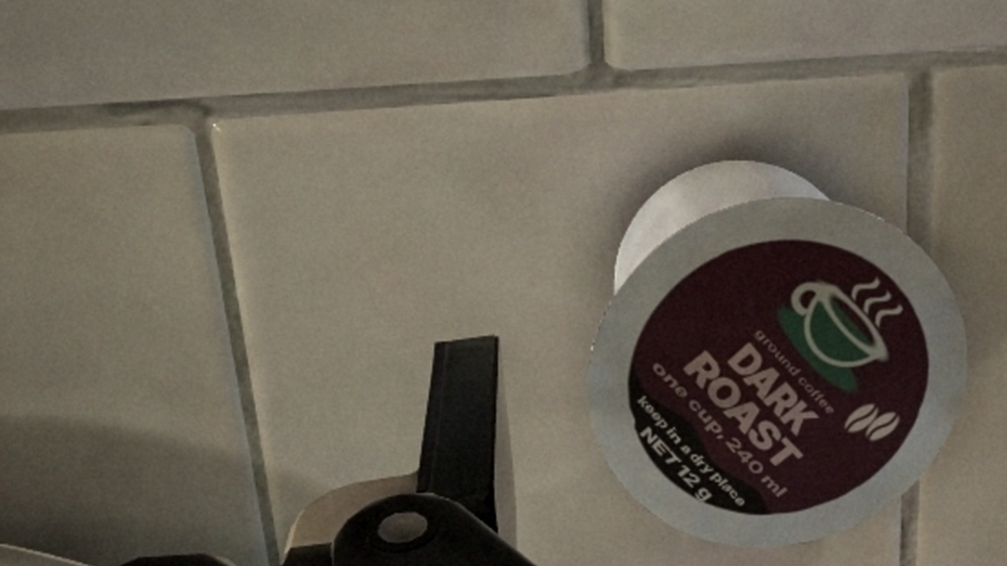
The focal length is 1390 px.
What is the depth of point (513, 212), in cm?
22.1
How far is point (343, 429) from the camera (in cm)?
23.4
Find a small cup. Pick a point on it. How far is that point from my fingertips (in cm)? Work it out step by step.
Where the fingertips would meet: at (789, 356), depth ≈ 16.8 cm
Small cup: at (728, 409), depth ≈ 18.4 cm
Ahead = object depth - fingertip depth = 18.4 - 16.8 = 1.6 cm
Right of the fingertips ≈ -0.6 cm
Down from the fingertips ≈ 0.8 cm
Total distance = √(ahead² + right² + down²) = √(1.6² + (-0.6)² + 0.8²) = 1.9 cm
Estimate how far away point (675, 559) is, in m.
0.246
